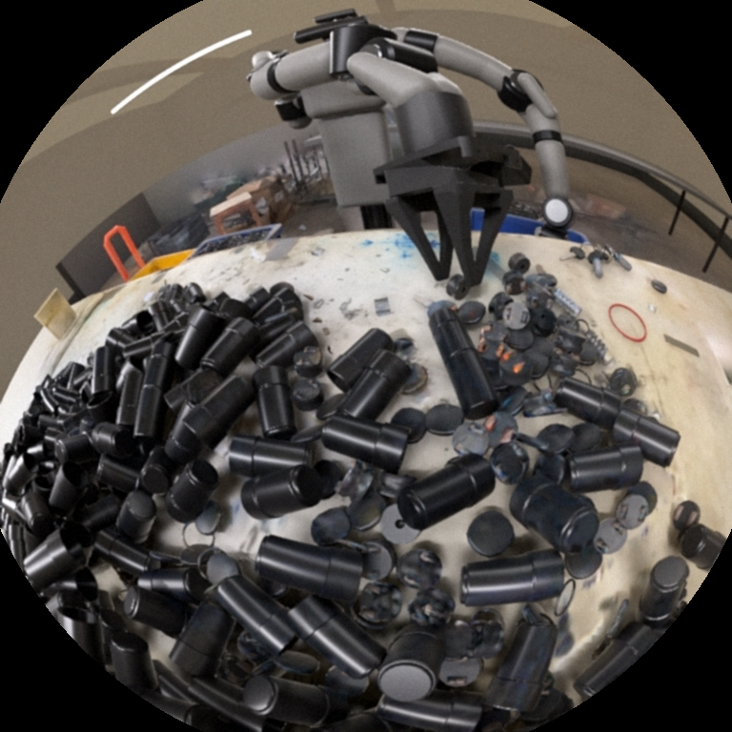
How far away does the point at x=612, y=394 sit from the point where this was shot in millimeters? -> About 117 mm.
How far from the camera would you say the point at x=492, y=589 is in millimeters? -> Depth: 76 mm.
Which is closer: the point at x=358, y=161, the long black cylinder at x=443, y=329? -> The long black cylinder at x=443, y=329, I think.
At what distance from the camera does the point at x=547, y=340 appear in millimeters? -> Roughly 162 mm from the viewpoint.
Find the distance between the point at x=363, y=136 and the camera. Give it in millimeters. -> That's 517 mm.
